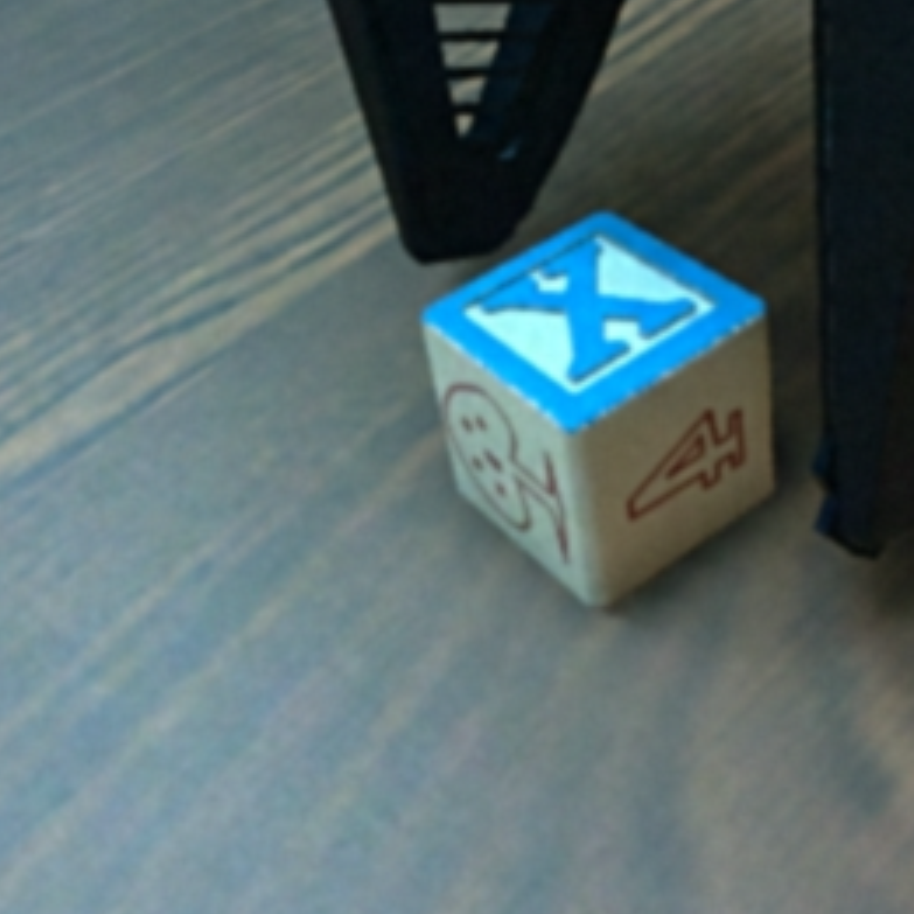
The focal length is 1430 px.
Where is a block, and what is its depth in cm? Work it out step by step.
Pixel: (597, 369)
Endpoints: (516, 259), (710, 539)
Size in pixels = sqrt((710 - 516)**2 + (539 - 259)**2) = 341 px
Physical size ~ 4.1 cm
Distance from the camera = focal length * physical size / size in pixels = 1430 * 4.1 / 341 = 17.2 cm
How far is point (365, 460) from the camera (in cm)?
19.7
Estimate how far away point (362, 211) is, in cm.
24.8
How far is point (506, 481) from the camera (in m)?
0.172
